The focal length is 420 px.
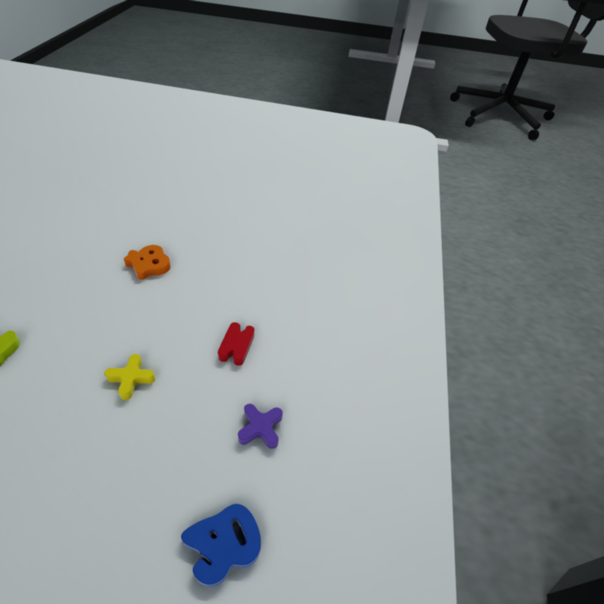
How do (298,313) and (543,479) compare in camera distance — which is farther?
(543,479)

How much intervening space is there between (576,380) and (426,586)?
1345mm

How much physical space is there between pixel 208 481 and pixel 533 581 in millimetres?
1025

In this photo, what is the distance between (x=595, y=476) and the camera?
110.5cm

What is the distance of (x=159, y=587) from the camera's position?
8.64 inches

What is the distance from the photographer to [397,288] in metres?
0.383

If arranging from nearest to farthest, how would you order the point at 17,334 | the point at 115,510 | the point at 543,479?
the point at 115,510 < the point at 17,334 < the point at 543,479

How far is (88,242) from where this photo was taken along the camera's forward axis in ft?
1.291

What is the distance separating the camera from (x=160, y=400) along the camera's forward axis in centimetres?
29.1

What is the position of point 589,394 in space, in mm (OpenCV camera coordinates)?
(879, 284, 1278)

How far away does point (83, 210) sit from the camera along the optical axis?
1.394 ft

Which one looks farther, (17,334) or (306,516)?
(17,334)

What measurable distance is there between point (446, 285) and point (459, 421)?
0.556m

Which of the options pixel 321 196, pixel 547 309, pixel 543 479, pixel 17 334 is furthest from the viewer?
pixel 547 309

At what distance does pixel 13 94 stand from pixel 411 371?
0.657 meters

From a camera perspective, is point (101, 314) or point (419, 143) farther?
point (419, 143)

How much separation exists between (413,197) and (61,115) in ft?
1.551

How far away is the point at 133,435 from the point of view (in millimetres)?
273

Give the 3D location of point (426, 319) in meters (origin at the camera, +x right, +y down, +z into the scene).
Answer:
(0.107, 0.015, 0.360)

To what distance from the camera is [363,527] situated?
24.6 cm

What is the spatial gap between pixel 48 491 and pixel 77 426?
4.1 cm

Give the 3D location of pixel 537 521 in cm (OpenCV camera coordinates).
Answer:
(57.3, 53.5, 101.8)

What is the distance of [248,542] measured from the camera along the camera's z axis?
0.229 m
